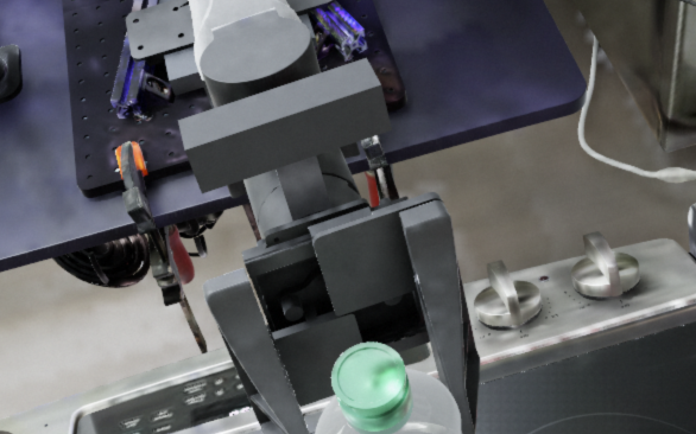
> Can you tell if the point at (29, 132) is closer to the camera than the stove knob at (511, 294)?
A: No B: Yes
A: No
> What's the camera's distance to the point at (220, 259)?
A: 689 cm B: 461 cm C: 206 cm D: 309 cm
C: 206 cm
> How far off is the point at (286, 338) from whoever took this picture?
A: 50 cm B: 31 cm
A: 50 cm
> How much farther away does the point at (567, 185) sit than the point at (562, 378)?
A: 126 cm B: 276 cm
A: 126 cm
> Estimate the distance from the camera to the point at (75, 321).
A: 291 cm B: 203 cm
B: 203 cm
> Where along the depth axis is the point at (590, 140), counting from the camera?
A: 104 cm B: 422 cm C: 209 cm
C: 209 cm
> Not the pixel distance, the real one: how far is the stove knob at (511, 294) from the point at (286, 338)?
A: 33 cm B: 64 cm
A: 33 cm
